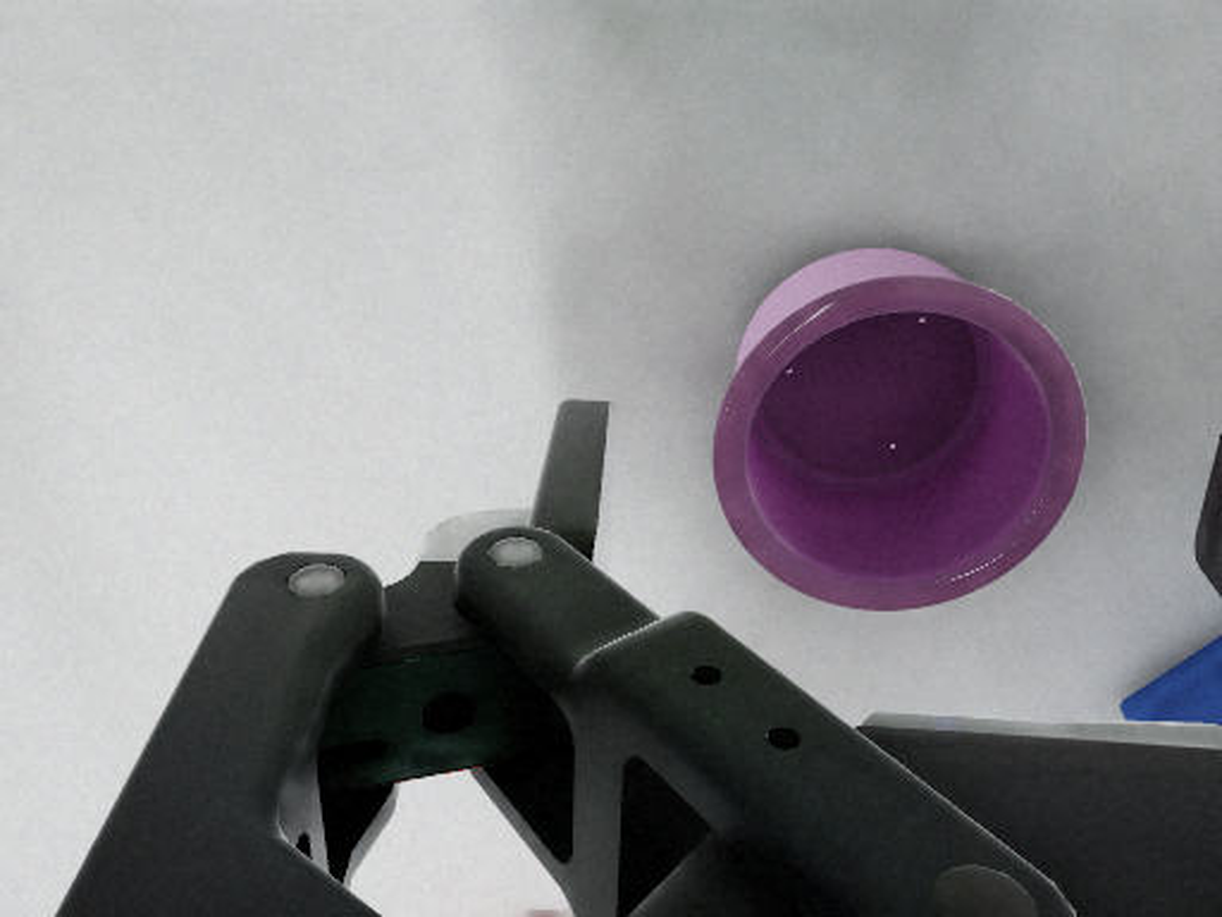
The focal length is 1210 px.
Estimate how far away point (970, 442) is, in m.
0.225
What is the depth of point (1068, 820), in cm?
8.8
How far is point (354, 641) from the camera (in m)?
0.107
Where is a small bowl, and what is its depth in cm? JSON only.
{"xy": [974, 440], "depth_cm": 22.4}
